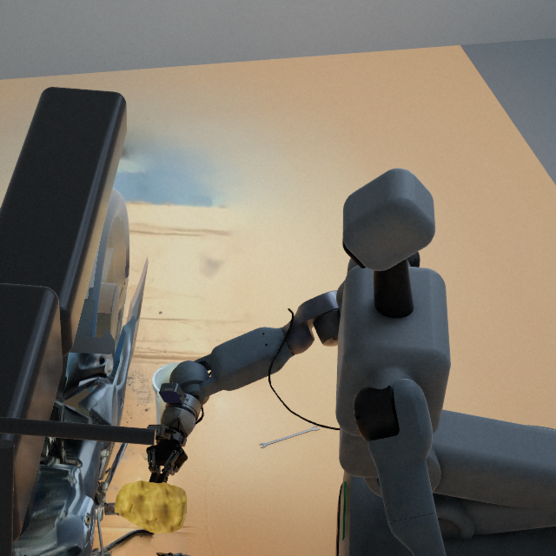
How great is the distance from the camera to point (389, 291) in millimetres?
2453

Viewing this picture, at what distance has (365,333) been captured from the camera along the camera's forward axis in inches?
96.57

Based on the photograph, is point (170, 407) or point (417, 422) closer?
point (417, 422)

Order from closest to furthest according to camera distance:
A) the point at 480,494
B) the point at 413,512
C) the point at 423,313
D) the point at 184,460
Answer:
the point at 413,512 < the point at 423,313 < the point at 480,494 < the point at 184,460

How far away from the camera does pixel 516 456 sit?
2700 mm

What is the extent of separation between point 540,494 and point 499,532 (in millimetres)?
144

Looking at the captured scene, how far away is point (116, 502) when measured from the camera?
2.724 meters

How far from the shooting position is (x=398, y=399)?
2.347 metres

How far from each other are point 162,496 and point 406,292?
2.250 ft

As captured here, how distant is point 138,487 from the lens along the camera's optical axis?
9.025 ft

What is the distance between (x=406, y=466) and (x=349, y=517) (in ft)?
1.753

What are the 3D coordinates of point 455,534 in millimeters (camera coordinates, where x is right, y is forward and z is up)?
(367, 2767, -530)

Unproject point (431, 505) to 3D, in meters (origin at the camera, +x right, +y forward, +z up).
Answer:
(0.269, 2.353, -0.399)

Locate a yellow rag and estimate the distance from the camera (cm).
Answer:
(135, 505), 271.4 cm

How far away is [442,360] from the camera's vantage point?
242.8cm

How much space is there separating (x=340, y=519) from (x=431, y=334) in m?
0.685

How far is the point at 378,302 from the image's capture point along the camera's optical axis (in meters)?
2.485

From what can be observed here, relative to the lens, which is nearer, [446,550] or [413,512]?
[413,512]
